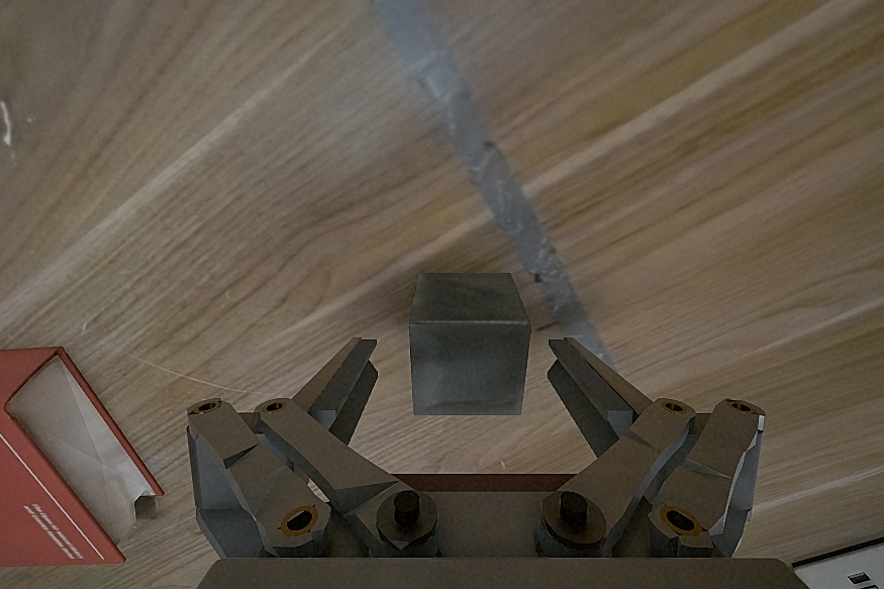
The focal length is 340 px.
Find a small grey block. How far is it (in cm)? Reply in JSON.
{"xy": [458, 363], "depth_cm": 15.9}
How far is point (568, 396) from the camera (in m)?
0.139
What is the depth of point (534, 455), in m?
0.262
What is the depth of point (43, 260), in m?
0.196
